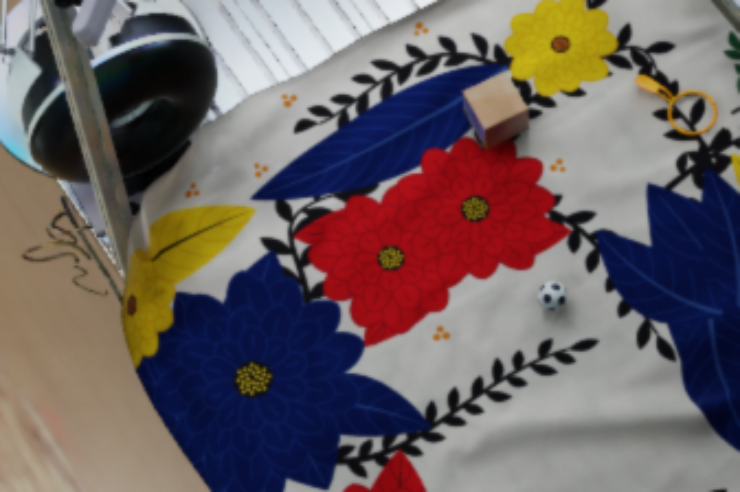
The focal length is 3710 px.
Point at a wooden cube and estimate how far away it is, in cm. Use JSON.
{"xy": [501, 121], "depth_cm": 448.9}
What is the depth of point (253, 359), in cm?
448.4
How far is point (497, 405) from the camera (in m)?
4.42
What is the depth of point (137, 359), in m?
4.49
